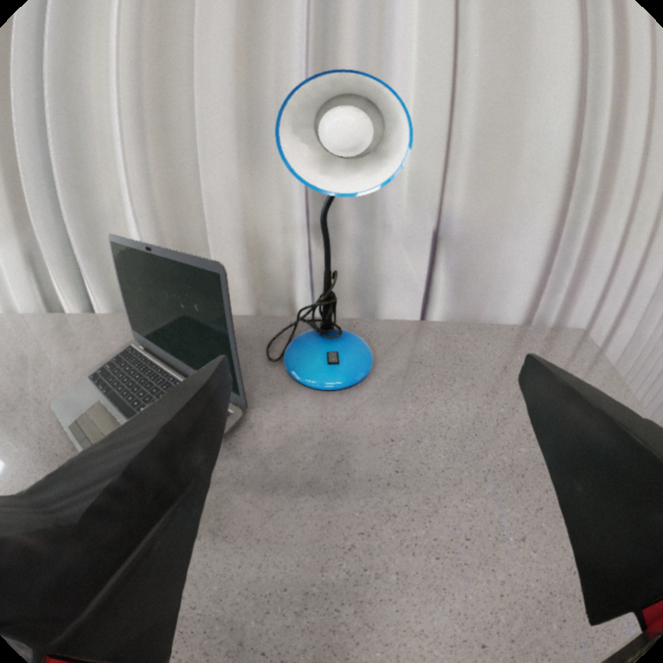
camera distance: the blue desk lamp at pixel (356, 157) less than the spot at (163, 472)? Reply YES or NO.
NO.
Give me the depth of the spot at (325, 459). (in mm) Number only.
356
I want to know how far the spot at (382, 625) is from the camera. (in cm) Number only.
19.7
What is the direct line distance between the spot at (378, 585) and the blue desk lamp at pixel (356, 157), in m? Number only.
0.462
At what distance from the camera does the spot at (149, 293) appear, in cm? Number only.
39.3
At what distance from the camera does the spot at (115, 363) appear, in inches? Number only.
17.9
